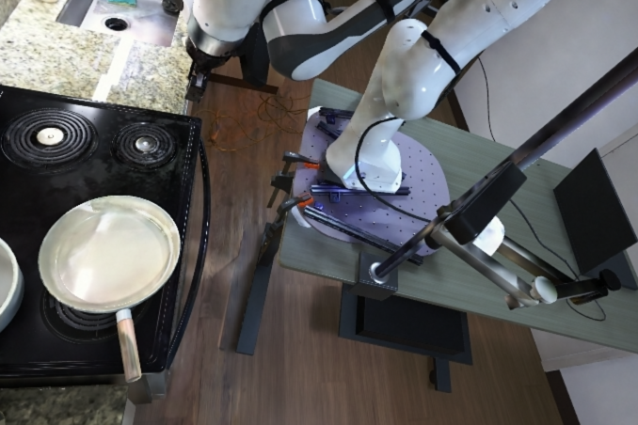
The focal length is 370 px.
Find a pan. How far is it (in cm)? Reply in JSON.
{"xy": [139, 257], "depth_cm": 91.6}
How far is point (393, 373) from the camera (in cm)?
188.8
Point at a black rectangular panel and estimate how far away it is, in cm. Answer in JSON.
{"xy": [589, 212], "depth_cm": 114.6}
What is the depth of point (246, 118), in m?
2.504
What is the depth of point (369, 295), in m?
0.922
